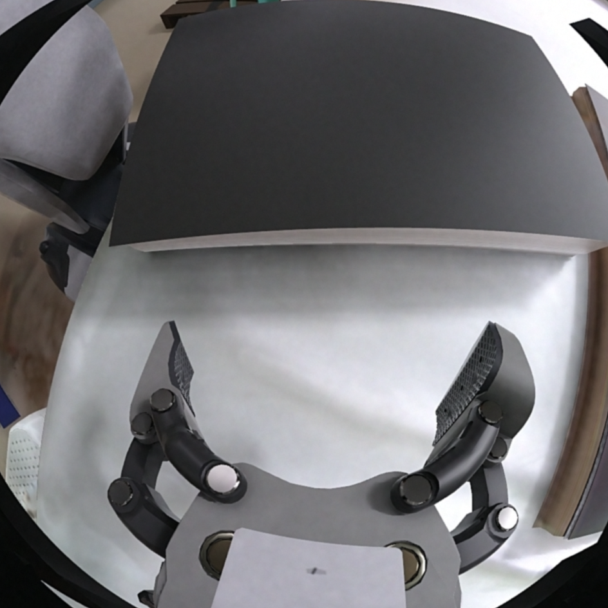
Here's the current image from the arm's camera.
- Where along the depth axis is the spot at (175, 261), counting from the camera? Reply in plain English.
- The spot at (175, 261) lies at roughly 9.0in from the camera.
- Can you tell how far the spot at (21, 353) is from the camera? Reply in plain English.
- The estimated depth of the spot at (21, 353) from the camera is 41.3in.
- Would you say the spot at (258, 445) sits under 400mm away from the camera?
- Yes.
